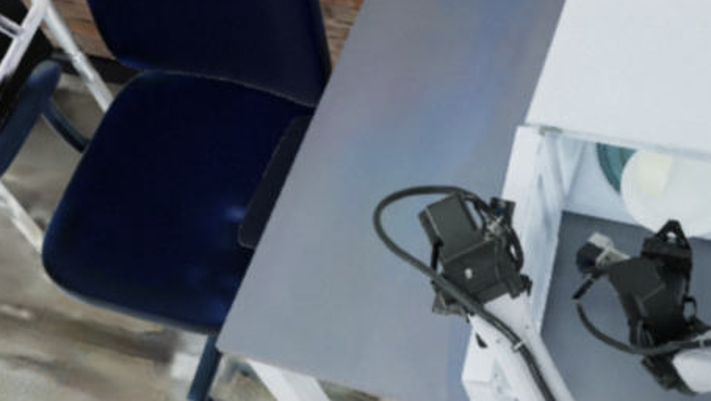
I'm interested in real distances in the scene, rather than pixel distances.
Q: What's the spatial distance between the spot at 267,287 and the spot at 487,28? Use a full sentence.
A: distance from the spot at 267,287 to the spot at 487,28 is roughly 0.55 metres
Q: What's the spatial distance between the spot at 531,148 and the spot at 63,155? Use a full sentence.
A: distance from the spot at 531,148 to the spot at 63,155 is roughly 1.74 metres
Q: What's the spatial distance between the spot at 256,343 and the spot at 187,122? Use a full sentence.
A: distance from the spot at 256,343 to the spot at 187,122 is roughly 0.72 metres
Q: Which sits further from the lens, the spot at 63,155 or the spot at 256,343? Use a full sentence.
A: Between the spot at 63,155 and the spot at 256,343, the one that lies farther from the camera is the spot at 63,155.
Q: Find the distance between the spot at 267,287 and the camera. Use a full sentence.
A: The camera is separated from the spot at 267,287 by 2.05 metres.
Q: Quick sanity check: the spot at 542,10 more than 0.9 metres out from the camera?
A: yes
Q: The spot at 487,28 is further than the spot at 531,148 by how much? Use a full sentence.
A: The distance from the camera to the spot at 487,28 minus the distance to the spot at 531,148 comes out to 0.43 metres.
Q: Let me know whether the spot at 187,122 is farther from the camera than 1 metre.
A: yes
